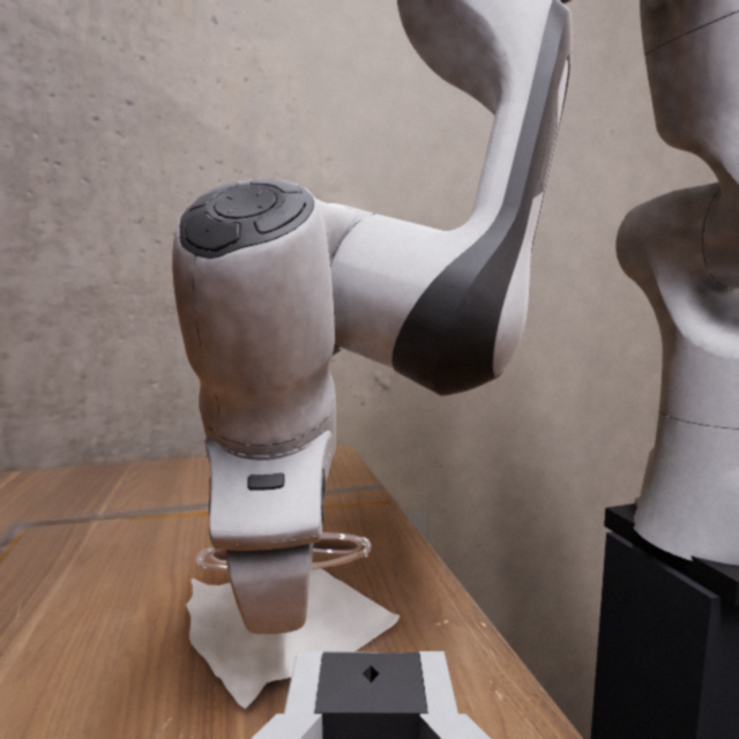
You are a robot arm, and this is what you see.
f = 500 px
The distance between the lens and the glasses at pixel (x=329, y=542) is 17.5in.
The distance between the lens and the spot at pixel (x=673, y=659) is 20.7in.
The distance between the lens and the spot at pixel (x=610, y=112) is 40.2in.
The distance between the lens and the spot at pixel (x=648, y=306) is 43.6in.
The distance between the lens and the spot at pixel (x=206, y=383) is 11.1in.
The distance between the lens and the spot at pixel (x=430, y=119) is 36.5in.
